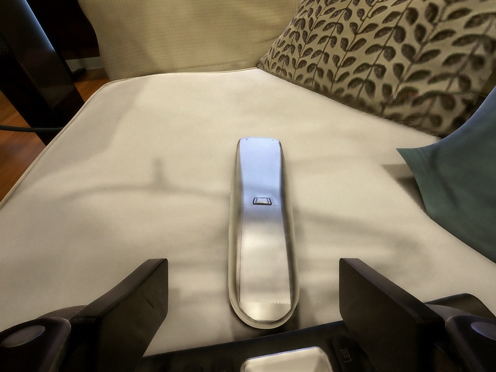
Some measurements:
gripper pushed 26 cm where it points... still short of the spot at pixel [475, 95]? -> Nope
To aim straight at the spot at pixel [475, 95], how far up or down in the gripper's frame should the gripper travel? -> Estimate: 13.0 cm up.
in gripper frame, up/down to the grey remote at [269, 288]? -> Estimate: 1.2 cm down.
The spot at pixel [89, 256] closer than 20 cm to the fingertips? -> Yep
